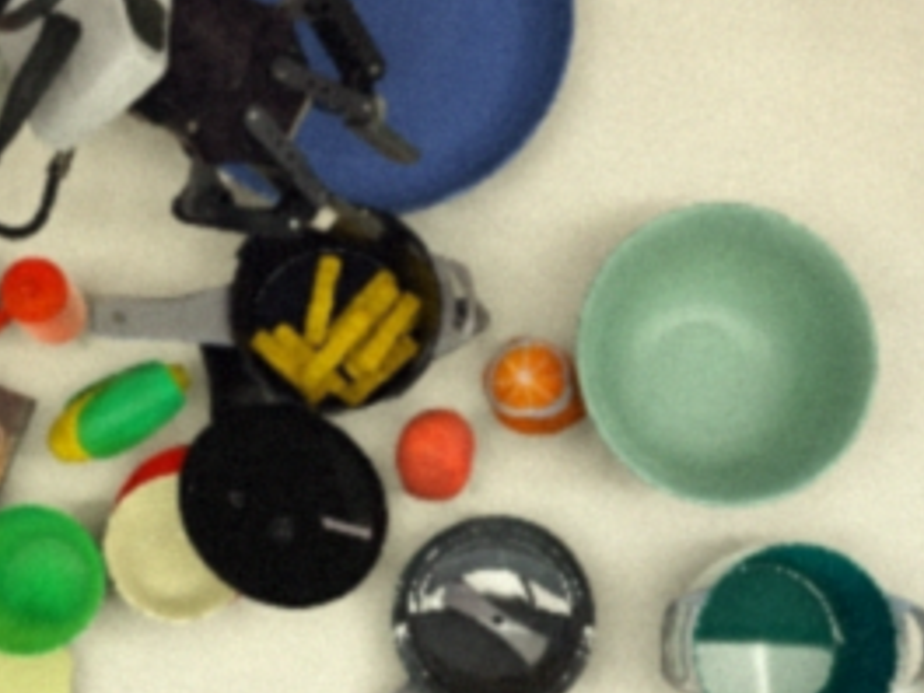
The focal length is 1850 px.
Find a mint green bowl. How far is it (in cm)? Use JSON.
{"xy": [747, 404], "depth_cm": 107.6}
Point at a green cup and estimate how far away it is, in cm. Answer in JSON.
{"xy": [19, 572], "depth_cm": 102.5}
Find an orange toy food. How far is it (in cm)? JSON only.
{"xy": [530, 369], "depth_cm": 103.4}
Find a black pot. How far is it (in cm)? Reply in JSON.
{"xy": [250, 302], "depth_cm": 105.4}
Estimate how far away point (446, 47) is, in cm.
108.6
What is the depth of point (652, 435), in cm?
106.0
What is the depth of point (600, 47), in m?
1.107
